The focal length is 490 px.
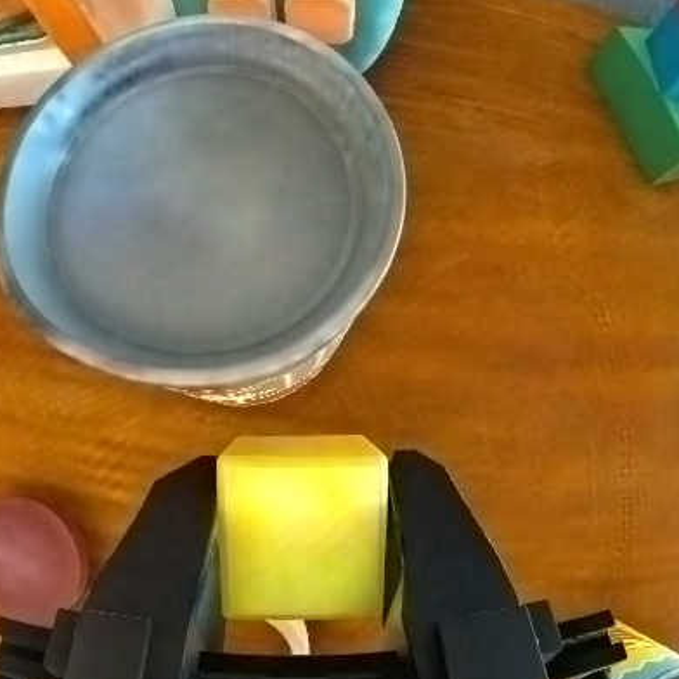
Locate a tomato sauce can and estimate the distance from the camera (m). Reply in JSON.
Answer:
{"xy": [191, 227], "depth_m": 0.076}

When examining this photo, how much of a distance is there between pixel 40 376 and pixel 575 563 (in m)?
0.19

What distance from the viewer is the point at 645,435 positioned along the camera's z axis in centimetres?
15.2

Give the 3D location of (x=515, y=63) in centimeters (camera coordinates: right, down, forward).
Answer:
(7.6, -11.3, 17.2)

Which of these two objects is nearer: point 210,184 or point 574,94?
point 210,184

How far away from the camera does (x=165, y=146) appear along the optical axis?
0.258 ft

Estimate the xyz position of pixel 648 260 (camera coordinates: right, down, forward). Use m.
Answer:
(0.121, -0.028, 0.163)

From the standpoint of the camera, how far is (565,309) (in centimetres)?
15.6

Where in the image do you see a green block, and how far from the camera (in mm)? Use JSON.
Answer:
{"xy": [653, 130], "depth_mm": 153}

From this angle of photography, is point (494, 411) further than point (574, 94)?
No

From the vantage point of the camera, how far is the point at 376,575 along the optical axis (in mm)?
79

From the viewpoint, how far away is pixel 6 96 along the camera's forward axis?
13.7cm

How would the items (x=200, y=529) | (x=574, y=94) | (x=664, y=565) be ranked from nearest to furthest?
1. (x=200, y=529)
2. (x=664, y=565)
3. (x=574, y=94)

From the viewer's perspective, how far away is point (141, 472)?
136 millimetres

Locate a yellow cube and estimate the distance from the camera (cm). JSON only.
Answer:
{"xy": [276, 534], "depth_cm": 7.8}

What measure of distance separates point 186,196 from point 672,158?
0.18 m

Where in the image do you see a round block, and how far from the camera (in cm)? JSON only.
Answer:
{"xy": [49, 567], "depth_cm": 11.5}

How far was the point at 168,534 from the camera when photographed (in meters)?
0.07

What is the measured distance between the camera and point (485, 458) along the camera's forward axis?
0.480ft

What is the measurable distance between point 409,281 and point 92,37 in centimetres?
11.9

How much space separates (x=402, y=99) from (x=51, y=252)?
0.452 feet
